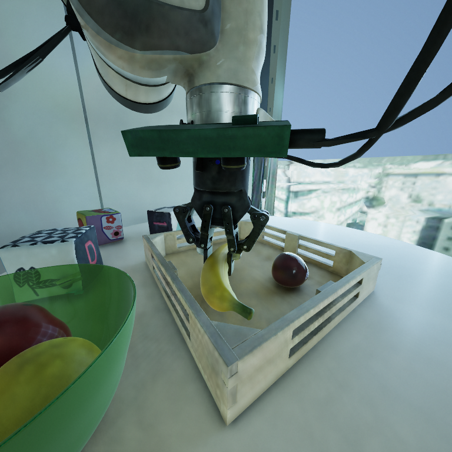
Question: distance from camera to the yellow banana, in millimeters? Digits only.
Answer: 198

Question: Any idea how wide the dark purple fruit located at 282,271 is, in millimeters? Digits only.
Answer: 53

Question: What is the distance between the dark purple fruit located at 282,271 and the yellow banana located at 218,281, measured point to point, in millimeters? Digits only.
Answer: 110

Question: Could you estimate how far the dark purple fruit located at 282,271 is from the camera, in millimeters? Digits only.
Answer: 257

